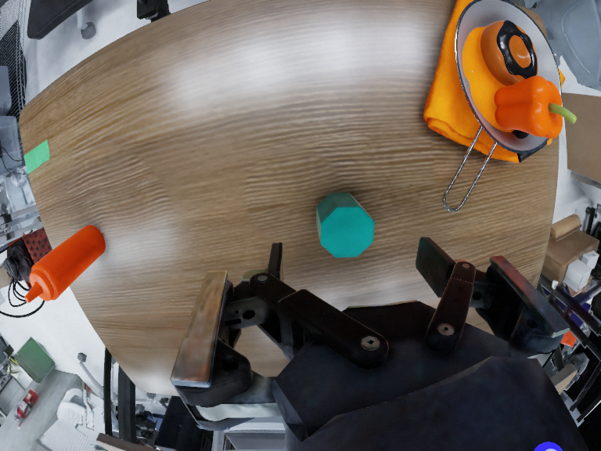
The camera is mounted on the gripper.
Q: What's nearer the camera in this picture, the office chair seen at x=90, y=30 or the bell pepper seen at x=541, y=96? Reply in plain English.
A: Between the office chair seen at x=90, y=30 and the bell pepper seen at x=541, y=96, the one closer to the camera is the bell pepper.
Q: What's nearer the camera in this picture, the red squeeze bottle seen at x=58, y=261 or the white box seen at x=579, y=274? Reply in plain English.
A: Between the red squeeze bottle seen at x=58, y=261 and the white box seen at x=579, y=274, the one closer to the camera is the red squeeze bottle.
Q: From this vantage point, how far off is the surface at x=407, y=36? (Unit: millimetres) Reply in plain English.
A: Relative to the camera, the surface at x=407, y=36 sits at a depth of 160 mm.
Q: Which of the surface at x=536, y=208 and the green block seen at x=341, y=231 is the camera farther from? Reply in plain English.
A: Comparing the green block seen at x=341, y=231 and the surface at x=536, y=208, the more distant object is the surface at x=536, y=208.
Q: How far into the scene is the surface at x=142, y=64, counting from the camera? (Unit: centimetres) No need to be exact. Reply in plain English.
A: Looking through the camera, the surface at x=142, y=64 is about 16 cm away.
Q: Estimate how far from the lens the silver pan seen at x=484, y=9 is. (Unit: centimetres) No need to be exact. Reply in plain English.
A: The silver pan seen at x=484, y=9 appears at a camera distance of 12 cm.
